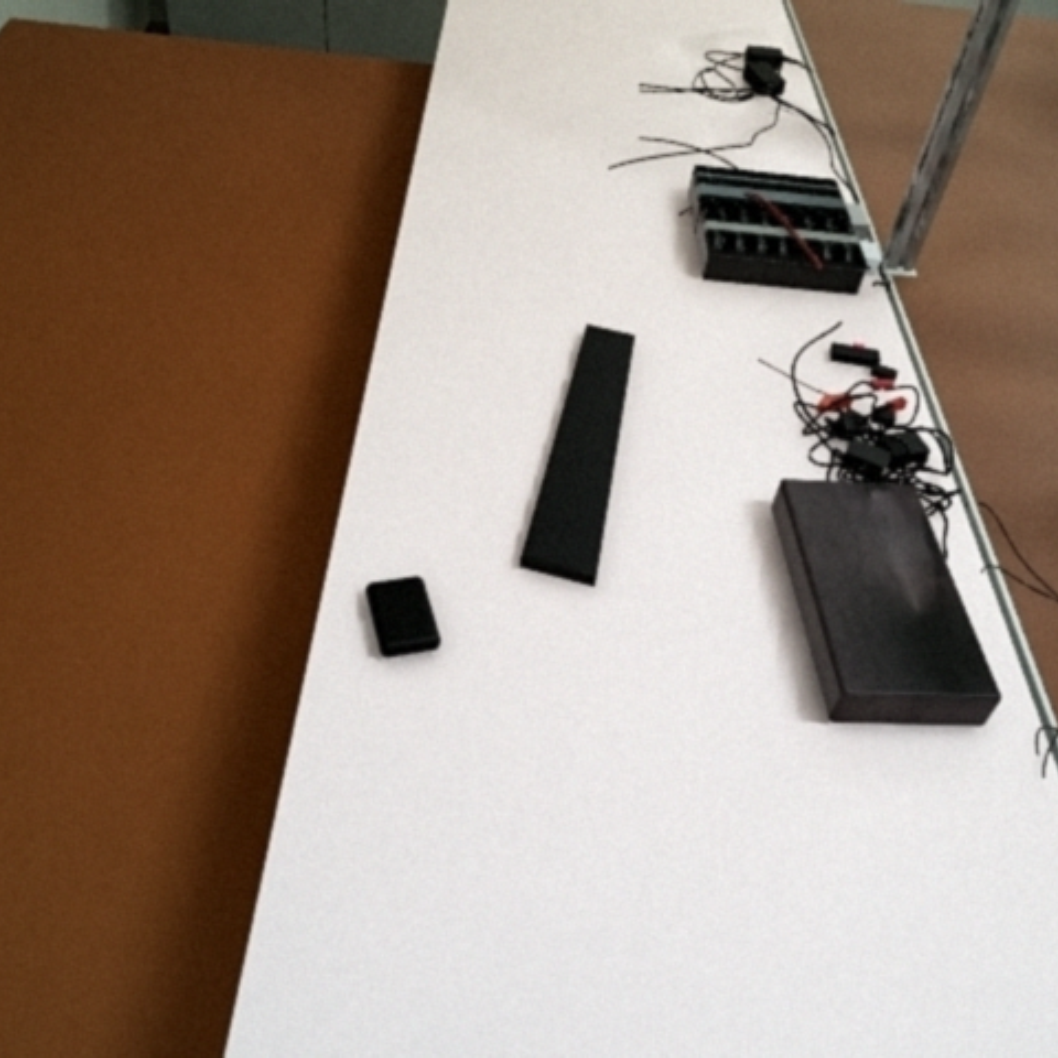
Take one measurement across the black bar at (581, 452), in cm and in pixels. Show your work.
Real size ≈ 7.5 cm
Endpoints: (551, 445), (614, 461)
Size in the image = √((614 - 551)² + (461 - 445)²) = 65 px
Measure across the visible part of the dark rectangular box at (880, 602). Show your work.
Real size ≈ 16.7 cm
Endpoints: (802, 624), (953, 582)
Size in the image = √((953 - 802)² + (624 - 582)²) = 157 px
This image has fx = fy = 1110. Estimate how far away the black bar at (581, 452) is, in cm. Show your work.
Distance = focal length · real size / size in the image = 1110 · 7.5 / 65 = 128.1 cm
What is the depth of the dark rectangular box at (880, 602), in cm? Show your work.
Distance = focal length · real size / size in the image = 1110 · 16.7 / 157 = 118.1 cm
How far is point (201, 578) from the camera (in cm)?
126.9
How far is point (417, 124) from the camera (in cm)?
211.0
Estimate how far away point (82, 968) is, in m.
0.95
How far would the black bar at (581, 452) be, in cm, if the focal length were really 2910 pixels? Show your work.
Distance = focal length · real size / size in the image = 2910 · 7.5 / 65 = 335.8 cm
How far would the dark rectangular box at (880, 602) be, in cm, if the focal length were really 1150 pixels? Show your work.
Distance = focal length · real size / size in the image = 1150 · 16.7 / 157 = 122.3 cm
